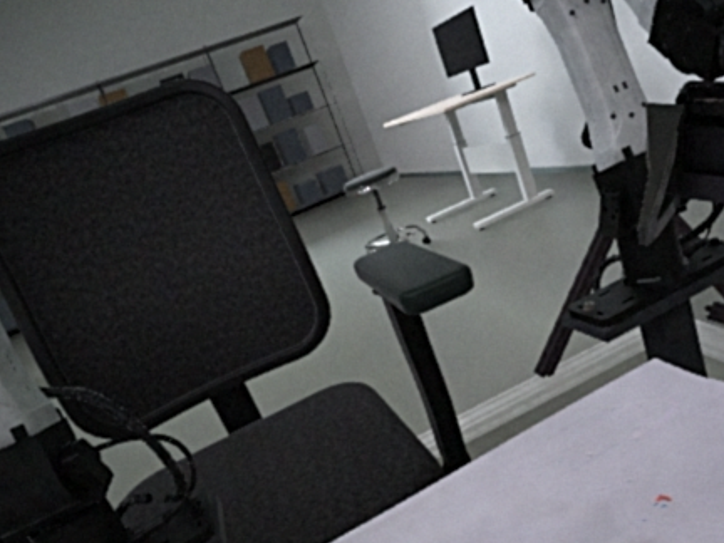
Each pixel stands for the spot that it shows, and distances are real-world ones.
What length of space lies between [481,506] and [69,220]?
890 millimetres

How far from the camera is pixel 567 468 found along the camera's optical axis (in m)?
0.44

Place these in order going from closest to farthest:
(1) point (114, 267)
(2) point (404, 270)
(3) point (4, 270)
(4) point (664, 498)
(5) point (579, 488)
(4) point (664, 498) < (5) point (579, 488) < (2) point (404, 270) < (3) point (4, 270) < (1) point (114, 267)

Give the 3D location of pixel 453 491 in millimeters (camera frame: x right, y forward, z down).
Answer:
(72, 471, 174)

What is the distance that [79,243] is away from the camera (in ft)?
3.52

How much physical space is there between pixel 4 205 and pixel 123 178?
0.597 feet

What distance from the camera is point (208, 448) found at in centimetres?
108.9

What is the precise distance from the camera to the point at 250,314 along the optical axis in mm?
1122

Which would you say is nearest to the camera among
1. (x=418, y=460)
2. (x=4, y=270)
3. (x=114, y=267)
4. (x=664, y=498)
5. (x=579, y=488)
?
(x=664, y=498)

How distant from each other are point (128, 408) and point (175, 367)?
0.10m

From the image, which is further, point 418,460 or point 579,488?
point 418,460

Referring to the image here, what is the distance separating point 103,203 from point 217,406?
40.7cm

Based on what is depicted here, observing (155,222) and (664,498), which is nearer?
(664,498)

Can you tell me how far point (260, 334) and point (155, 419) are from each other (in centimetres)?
23.1

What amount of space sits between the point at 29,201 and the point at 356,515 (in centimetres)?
73.9

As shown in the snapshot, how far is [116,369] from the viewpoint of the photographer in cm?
106.6

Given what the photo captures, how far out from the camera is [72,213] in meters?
1.07

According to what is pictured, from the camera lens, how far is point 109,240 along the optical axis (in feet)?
3.57

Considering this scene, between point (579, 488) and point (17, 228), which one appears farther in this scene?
point (17, 228)

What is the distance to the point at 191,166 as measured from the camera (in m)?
1.11

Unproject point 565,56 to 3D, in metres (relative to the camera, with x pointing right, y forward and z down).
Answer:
(0.210, 0.631, -0.221)

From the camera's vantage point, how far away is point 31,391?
50.4cm

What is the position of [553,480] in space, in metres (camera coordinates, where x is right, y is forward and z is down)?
(0.142, 0.437, 0.154)
